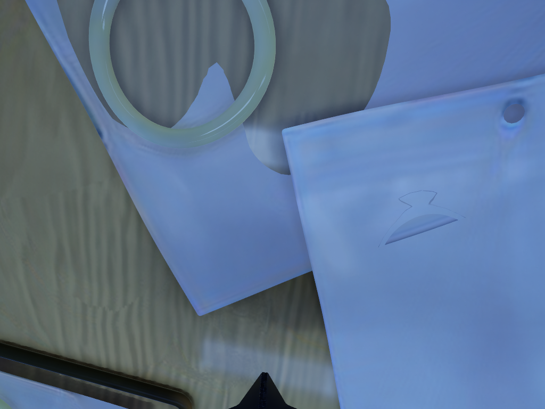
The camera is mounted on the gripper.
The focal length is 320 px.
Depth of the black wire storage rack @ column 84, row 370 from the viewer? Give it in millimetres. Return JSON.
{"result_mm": 170}

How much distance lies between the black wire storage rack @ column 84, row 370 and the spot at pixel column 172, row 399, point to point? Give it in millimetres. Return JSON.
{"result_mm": 49}

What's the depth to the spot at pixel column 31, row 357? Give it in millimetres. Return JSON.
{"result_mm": 172}

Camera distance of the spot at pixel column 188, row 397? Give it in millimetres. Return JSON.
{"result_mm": 168}

